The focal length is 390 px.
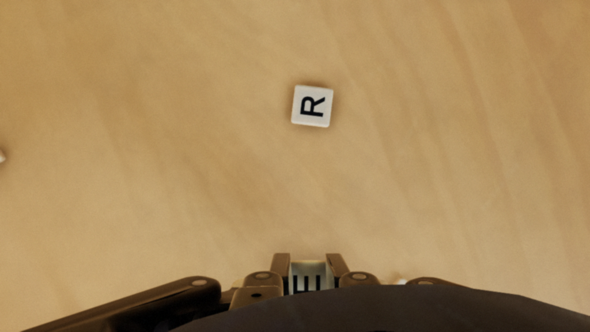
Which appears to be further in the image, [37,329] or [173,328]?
[173,328]

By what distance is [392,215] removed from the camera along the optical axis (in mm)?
193

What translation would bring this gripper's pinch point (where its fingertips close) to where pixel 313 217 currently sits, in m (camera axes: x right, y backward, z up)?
(0.004, -0.029, 0.021)

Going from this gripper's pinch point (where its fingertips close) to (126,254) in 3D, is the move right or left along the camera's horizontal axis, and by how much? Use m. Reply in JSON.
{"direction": "left", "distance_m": 0.088}

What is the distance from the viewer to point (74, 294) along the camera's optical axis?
0.191 m

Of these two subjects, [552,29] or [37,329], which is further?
[552,29]

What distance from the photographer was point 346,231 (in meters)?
0.193

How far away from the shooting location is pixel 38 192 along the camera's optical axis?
19.0cm

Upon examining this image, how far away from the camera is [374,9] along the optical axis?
0.631ft

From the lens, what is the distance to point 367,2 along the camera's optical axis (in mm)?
192

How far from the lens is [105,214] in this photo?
0.627 ft

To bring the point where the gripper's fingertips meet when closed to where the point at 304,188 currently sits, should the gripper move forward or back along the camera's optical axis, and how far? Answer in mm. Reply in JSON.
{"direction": "forward", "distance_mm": 29}

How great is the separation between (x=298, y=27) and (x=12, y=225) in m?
0.170

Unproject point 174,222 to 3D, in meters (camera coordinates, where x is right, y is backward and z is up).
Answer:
(-0.059, -0.192, -0.028)

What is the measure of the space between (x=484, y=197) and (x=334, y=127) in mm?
83

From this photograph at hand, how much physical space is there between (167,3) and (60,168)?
96mm

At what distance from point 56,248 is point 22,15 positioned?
11.4cm

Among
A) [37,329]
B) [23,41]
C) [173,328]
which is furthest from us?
[23,41]

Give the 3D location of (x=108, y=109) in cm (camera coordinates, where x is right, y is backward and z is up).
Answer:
(-9.1, -19.1, 2.7)

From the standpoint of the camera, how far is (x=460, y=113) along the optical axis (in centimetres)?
19.3

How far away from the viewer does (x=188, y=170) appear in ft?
0.628

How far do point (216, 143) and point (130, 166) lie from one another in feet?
0.142

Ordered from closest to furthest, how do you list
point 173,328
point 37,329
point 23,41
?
point 37,329 → point 173,328 → point 23,41

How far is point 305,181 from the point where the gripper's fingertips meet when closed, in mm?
48

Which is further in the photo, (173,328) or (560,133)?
(560,133)

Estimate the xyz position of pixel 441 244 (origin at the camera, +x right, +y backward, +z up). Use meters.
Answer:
(0.073, -0.194, -0.039)

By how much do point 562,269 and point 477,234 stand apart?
0.046m
